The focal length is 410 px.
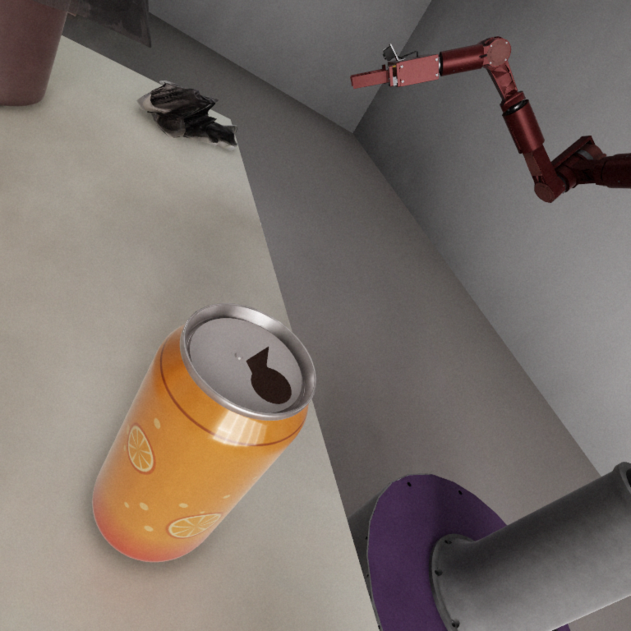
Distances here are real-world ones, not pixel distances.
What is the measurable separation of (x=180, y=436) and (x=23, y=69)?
0.444m

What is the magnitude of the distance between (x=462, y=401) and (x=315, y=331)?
2.864ft

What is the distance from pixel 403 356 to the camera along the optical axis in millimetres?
2101

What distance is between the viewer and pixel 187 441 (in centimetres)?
13.8

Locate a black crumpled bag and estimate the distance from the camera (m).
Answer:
(181, 103), 0.559 m

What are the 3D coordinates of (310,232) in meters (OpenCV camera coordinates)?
(-0.029, -0.529, 2.636)

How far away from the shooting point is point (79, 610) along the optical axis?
170 millimetres

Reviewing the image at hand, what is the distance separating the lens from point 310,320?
188.9 cm

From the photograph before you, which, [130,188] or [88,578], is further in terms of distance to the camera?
[130,188]

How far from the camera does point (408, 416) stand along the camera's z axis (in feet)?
5.766

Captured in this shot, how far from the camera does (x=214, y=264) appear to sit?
0.401 m

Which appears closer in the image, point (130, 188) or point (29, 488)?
point (29, 488)

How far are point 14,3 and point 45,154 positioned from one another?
120 mm

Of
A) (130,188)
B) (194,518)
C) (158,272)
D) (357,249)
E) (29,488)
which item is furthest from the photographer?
(357,249)

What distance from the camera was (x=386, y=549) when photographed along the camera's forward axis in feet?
2.737

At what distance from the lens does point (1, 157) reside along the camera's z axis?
34.9cm

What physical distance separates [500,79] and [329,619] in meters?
1.066

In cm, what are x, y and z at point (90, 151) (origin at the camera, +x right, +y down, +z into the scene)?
(-23.5, -17.2, 43.1)
